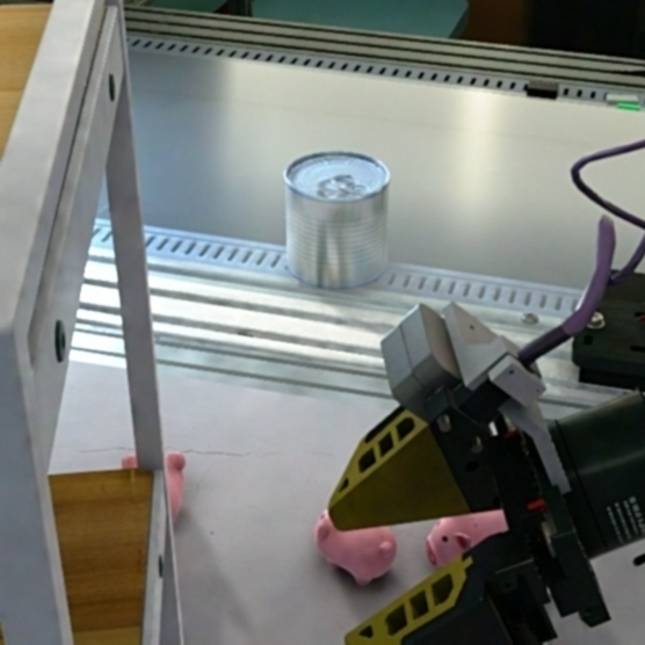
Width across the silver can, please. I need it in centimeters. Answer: 7.1
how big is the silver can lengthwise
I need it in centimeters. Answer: 10.5
